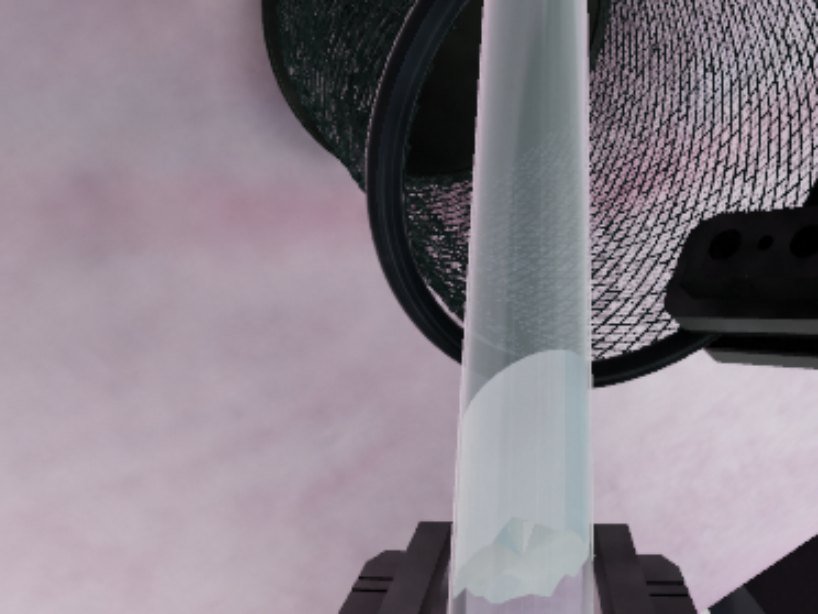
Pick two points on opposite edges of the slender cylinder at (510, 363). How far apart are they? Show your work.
Real size ≈ 2.0 cm
Edges: (461, 364), (591, 362)
Apparent size = √((591 - 461)² + (364 - 362)²) = 130 px
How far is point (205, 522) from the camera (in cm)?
29.5
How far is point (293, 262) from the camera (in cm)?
25.4
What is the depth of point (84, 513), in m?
0.275
